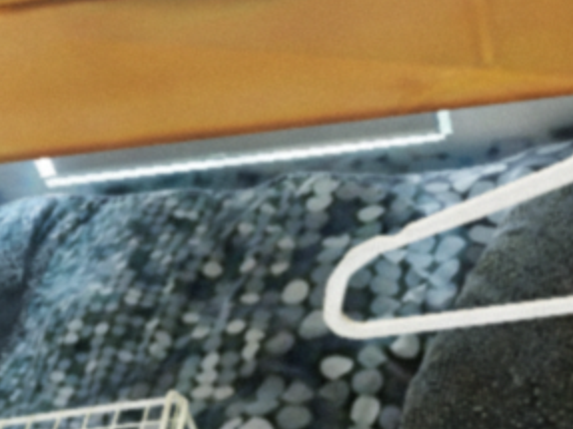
distance camera to the spot at pixel (502, 392): 3.5 feet
closer one (the spot at pixel (188, 350), the spot at pixel (142, 206)): the spot at pixel (188, 350)
lens-to-spot at pixel (398, 22) distance: 1.8 feet
the spot at pixel (62, 246)–the spot at pixel (142, 206) distance: 0.5 feet
measured depth of the spot at pixel (372, 86): 1.8 feet
the spot at pixel (502, 392) distance from the spot at pixel (398, 22): 2.1 feet
depth at the spot at pixel (406, 348): 4.4 feet
the spot at pixel (62, 246) z distance from camera: 5.9 feet
